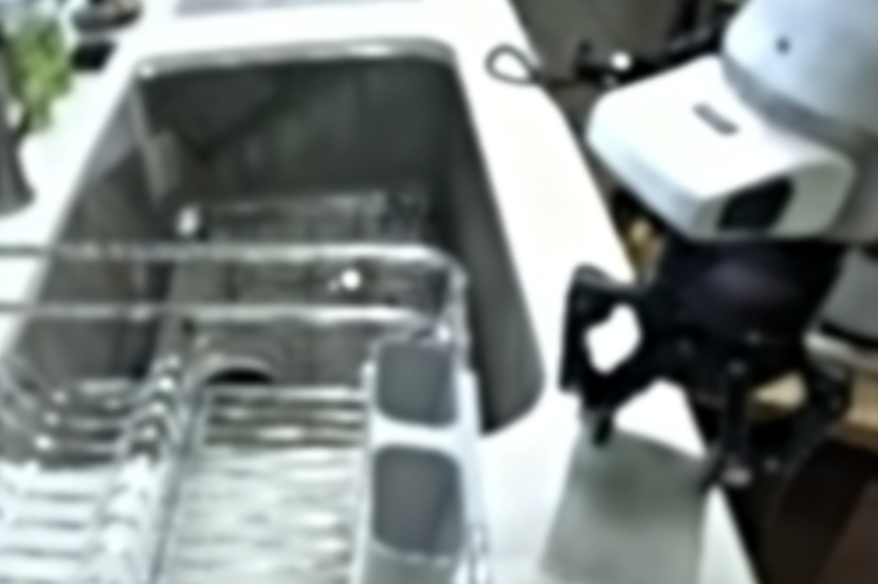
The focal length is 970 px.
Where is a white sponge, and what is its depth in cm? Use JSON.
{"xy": [610, 540], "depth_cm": 43.6}
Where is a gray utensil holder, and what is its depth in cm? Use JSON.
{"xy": [432, 508], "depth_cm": 47.4}
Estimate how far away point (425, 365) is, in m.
0.527
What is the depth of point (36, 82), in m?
0.936
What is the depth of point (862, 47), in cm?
28.8
